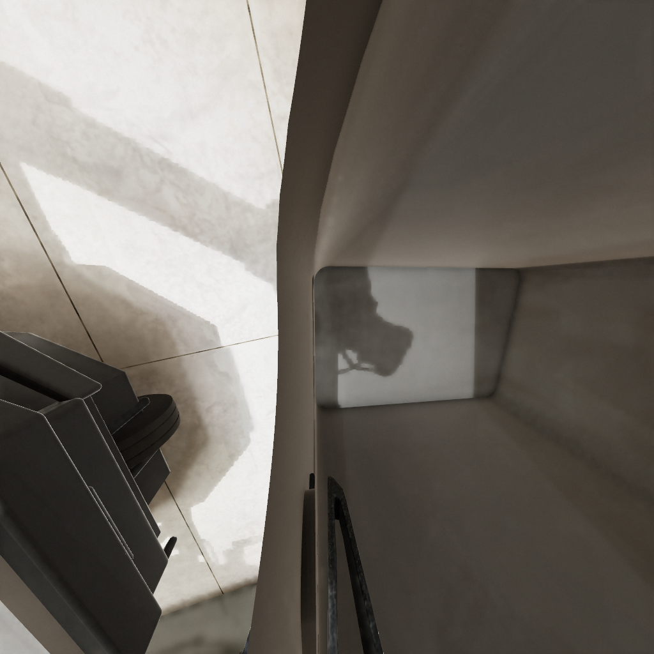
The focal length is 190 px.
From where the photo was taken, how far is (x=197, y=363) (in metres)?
0.323

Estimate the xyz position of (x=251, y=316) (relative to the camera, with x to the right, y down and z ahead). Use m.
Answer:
(-0.123, -0.017, 0.319)

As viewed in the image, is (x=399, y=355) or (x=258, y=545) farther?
(x=258, y=545)

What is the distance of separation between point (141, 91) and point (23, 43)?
0.114 m

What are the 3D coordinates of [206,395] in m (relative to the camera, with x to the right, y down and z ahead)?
(-0.210, 0.119, 0.338)

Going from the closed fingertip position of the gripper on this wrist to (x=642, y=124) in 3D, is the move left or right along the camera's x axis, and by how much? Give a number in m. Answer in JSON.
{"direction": "right", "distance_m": 0.060}

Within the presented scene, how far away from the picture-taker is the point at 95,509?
0.461 feet

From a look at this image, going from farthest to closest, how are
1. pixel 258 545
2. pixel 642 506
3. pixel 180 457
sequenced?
1. pixel 258 545
2. pixel 180 457
3. pixel 642 506

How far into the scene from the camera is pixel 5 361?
0.141 m

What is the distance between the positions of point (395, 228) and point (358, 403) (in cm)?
29.2

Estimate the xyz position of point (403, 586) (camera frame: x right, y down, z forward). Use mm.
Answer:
(55, 186, 139)

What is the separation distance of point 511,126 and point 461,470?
0.983 ft

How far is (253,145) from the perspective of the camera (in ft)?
0.877

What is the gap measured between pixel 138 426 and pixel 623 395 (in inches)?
22.19

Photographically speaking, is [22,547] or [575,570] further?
[575,570]

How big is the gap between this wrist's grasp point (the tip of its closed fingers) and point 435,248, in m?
0.167

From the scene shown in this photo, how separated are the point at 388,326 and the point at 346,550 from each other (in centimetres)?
25.9

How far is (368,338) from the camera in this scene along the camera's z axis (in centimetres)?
30.0

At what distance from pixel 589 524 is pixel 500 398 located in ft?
0.612

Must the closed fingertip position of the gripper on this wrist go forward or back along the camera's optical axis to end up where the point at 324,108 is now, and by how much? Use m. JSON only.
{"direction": "back", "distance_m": 0.070}

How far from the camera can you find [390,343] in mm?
307

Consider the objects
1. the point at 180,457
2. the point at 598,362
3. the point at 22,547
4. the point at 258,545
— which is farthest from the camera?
the point at 258,545

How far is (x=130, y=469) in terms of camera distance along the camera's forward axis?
235 millimetres

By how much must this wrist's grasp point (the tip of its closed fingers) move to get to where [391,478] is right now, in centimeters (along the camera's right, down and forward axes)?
(7.5, 9.2, 12.5)

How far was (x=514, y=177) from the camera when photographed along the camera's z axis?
5.1cm

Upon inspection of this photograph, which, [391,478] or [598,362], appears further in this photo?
[598,362]

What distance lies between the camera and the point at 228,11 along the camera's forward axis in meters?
0.234
